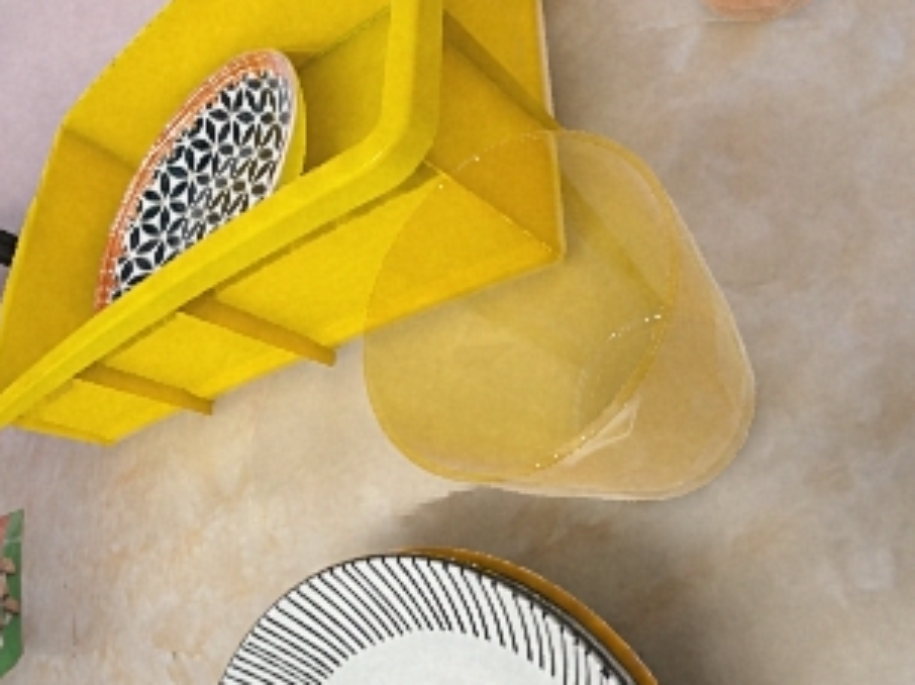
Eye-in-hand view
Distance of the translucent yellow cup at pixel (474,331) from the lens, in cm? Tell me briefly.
Estimated at 21.1 centimetres.
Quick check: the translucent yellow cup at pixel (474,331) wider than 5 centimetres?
Yes
